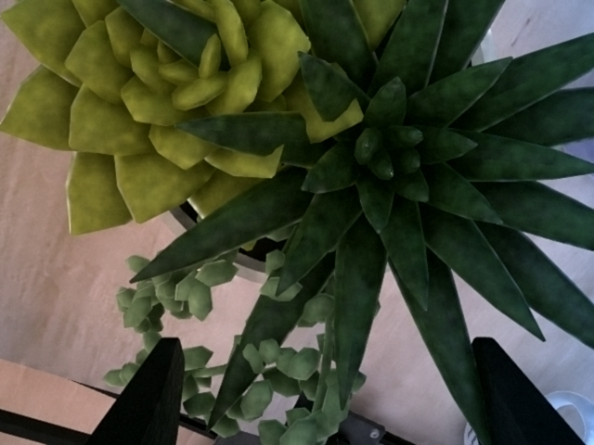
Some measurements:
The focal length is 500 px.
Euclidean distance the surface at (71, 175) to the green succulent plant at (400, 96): 6.9 centimeters
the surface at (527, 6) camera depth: 34.3 centimeters
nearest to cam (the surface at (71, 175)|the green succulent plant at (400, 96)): The green succulent plant at (400, 96)
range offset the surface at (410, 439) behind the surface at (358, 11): 39.4 centimeters
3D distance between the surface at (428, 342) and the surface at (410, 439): 43.7 centimeters
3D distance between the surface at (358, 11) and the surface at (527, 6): 30.6 centimeters
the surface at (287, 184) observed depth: 10.4 centimeters
